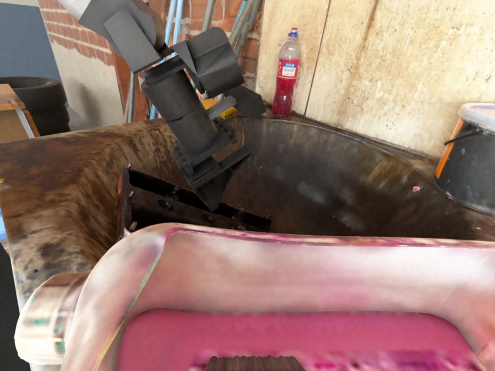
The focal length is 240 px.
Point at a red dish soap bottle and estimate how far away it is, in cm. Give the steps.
Position in the image: (284, 72)
Edges: (276, 76), (296, 80)
Apparent size = sqrt((296 - 276)^2 + (80 - 76)^2) = 20 px
Physical size ≈ 5.7 cm
Depth = focal length * physical size / apparent size = 240 * 5.7 / 20 = 68.4 cm
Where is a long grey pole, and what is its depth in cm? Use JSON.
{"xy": [130, 105], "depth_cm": 97.1}
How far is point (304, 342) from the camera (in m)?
0.168
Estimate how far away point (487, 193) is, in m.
0.368
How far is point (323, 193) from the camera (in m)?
0.672
